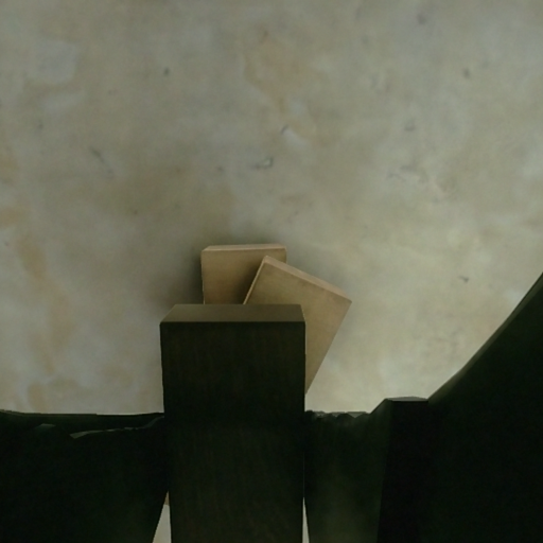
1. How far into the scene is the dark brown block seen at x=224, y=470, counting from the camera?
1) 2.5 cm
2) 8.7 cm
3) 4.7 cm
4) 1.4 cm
2
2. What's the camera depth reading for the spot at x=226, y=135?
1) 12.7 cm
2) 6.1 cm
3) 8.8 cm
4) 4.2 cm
1
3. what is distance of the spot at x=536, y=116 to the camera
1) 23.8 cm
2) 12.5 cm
2
